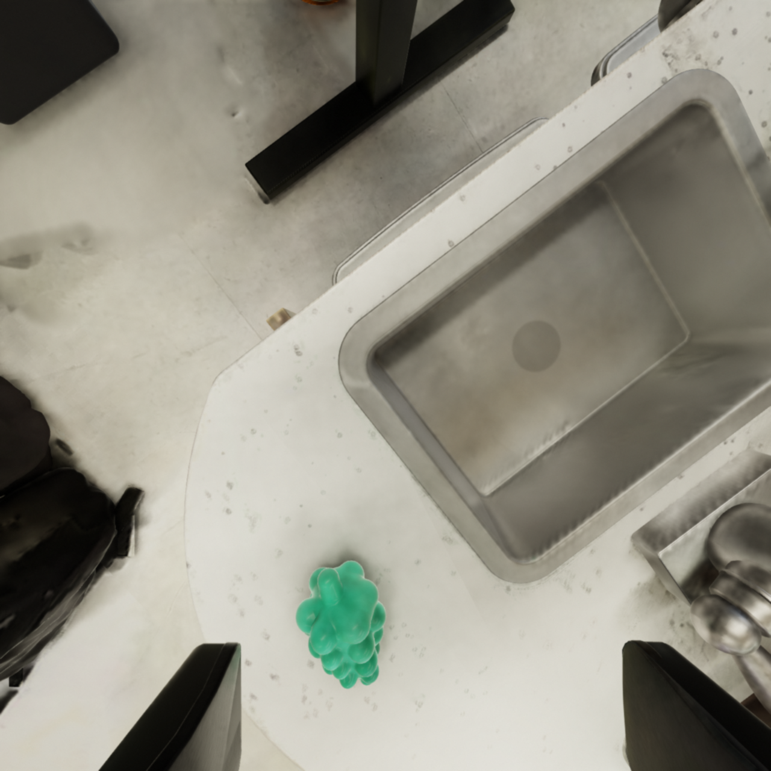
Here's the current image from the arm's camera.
Relative to the gripper's fingertips, the spot at pixel column 335, row 492 is positioned 3.6 cm left, 0.1 cm up and 12.3 cm forward.
You point straight at the spot at pixel column 670, row 276 after moving 20.0 cm right and 14.2 cm up.
The straight-line distance between the gripper tips and the green toy at column 336, row 623 is 11.3 cm.
